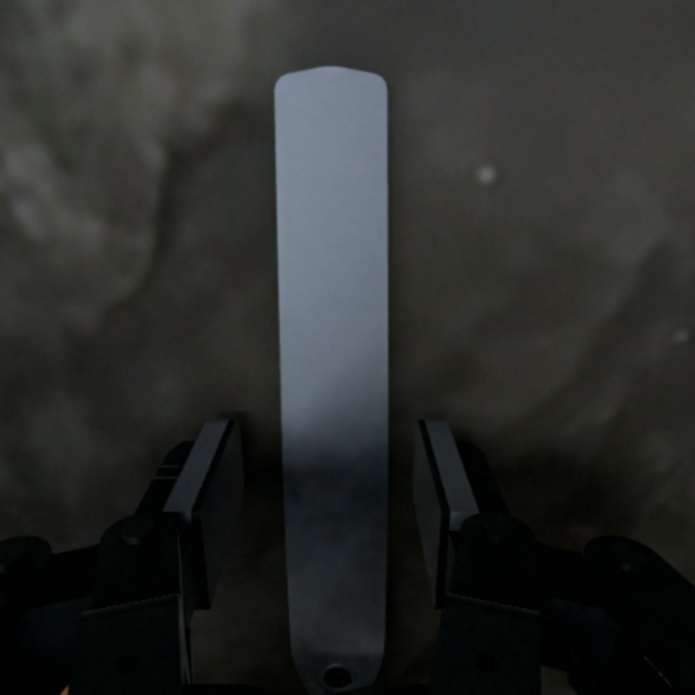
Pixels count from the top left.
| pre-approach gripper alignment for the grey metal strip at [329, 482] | right 0.0 inches; down 0.3 inches |
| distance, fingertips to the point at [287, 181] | 2.5 inches |
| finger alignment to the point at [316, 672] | left 0.2 inches; down 2.8 inches |
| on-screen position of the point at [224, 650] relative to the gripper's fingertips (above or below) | below |
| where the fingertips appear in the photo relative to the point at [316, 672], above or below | above |
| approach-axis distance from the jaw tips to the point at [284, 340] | 0.2 inches |
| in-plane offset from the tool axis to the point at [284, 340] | left 0.4 inches; up 1.1 inches |
